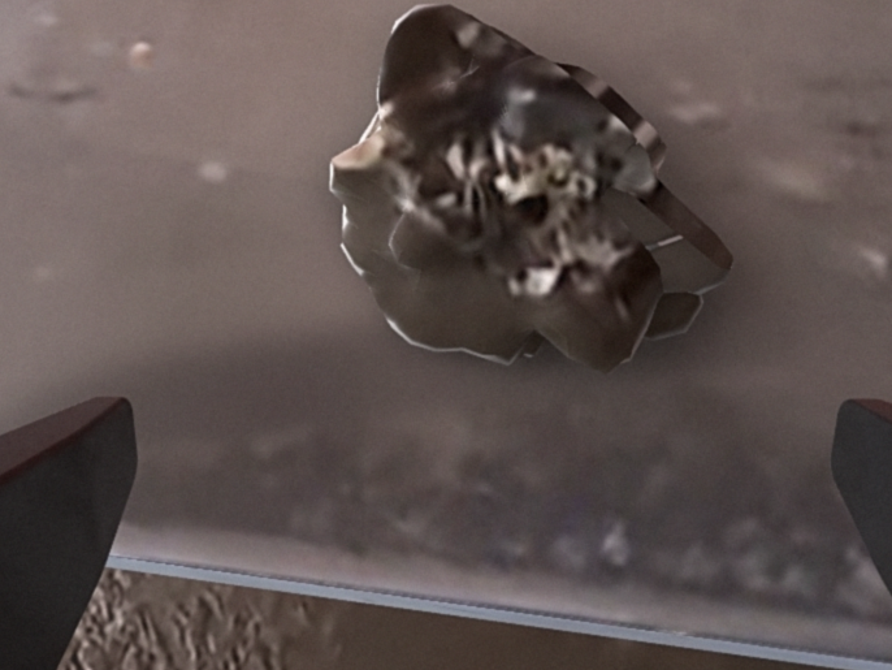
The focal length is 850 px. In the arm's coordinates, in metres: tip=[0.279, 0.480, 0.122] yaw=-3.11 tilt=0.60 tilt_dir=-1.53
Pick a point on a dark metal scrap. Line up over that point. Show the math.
Dark metal scrap: pixel (509, 247)
Spot straight below the gripper: (456, 486)
Error right in the image ≈ 0.014 m
Error up in the image ≈ 0.061 m
Image right, in the arm's axes = (cos(yaw), sin(yaw)) = (cos(-3.11), sin(-3.11)) = (-1.000, -0.032)
Image up, in the arm's axes = (-sin(yaw), cos(yaw)) = (0.032, -1.000)
Move = error right · image right + error up · image up = 0.014 · (-1.000, -0.032) + 0.061 · (0.032, -1.000) = (-0.012, -0.061) m
Target = tip + move = (0.279, 0.480) + (-0.012, -0.061) = (0.267, 0.419) m
Length of the move = √((-0.012)² + (-0.061)²) = 0.062 m
Already lined up (within 0.02 m)? 0.062 ≥ 0.02, so no
